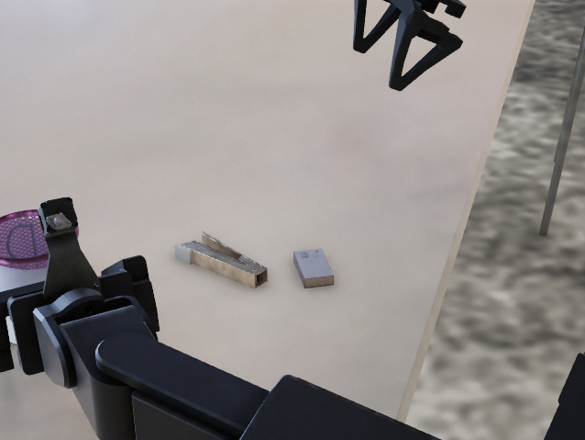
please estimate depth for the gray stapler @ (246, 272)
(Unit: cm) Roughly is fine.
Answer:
120 centimetres
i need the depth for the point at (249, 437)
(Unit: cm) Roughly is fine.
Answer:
78 centimetres
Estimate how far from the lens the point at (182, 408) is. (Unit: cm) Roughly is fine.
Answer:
84 centimetres
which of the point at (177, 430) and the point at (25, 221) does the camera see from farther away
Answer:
the point at (25, 221)
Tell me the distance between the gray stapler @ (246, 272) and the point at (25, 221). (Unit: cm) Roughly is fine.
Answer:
21 centimetres
